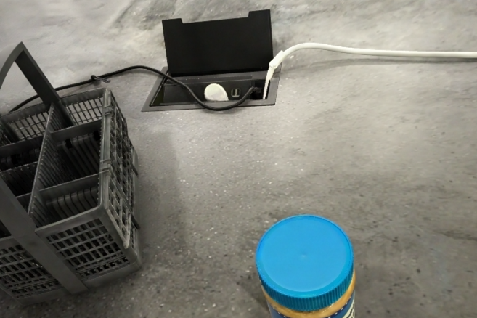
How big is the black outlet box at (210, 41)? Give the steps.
Actual size ≈ 19.9 cm
Edge pixels: (164, 45), (272, 38)
Size in pixels = √((272 − 164)² + (45 − 38)²) = 108 px
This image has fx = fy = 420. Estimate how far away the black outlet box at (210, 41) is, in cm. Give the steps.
Depth = focal length × actual size / size in pixels = 420 × 19.9 / 108 = 77.4 cm
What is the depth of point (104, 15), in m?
1.02
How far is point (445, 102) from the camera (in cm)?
59.6
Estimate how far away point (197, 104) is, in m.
0.69
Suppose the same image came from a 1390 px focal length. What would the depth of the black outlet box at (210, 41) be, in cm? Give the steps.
Depth = focal length × actual size / size in pixels = 1390 × 19.9 / 108 = 256.1 cm
